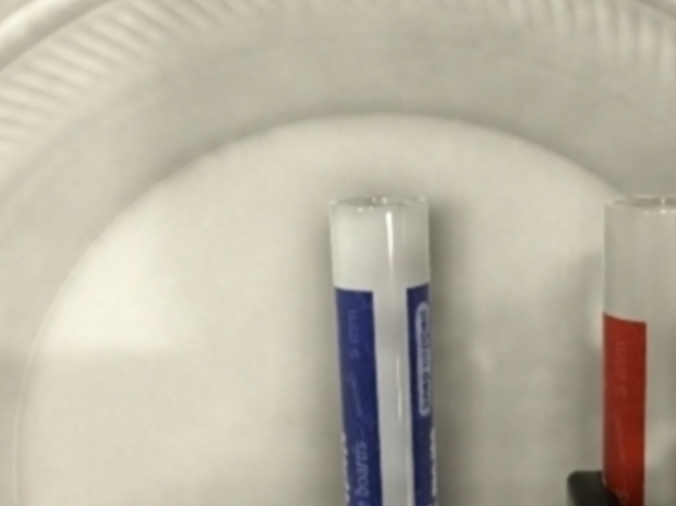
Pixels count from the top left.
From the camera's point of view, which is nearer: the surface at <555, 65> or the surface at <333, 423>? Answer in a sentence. In this photo, of the surface at <555, 65> and the surface at <333, 423>, the one closer to the camera is the surface at <555, 65>.
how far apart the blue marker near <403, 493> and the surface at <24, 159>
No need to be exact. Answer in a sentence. distance from the blue marker near <403, 493> to the surface at <24, 159> is roughly 9 cm
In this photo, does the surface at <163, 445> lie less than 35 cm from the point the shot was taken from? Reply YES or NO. YES
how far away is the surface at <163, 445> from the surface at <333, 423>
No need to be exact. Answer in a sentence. The segment joining the surface at <333, 423> and the surface at <163, 445> has a length of 4 cm.
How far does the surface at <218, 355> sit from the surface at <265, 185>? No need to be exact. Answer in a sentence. In the real scene, the surface at <265, 185> and the surface at <218, 355> are separated by 4 cm, point to point.
